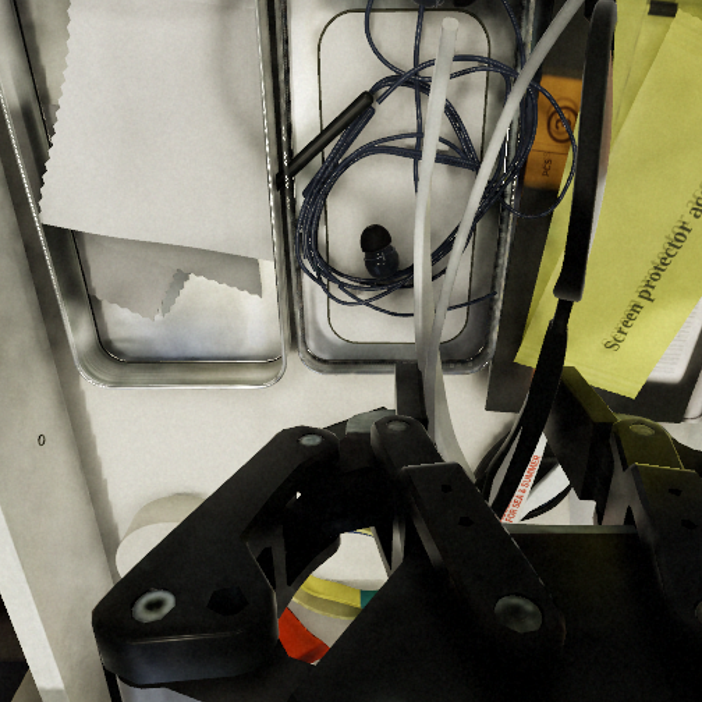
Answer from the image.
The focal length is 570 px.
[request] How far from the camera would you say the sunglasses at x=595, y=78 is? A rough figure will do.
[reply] 10 cm, roughly.
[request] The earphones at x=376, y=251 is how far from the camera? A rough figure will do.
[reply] The camera is 22 cm from the earphones at x=376, y=251.
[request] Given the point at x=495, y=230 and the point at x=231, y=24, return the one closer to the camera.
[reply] That would be the point at x=231, y=24.
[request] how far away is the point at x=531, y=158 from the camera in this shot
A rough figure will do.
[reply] 21 cm from the camera.
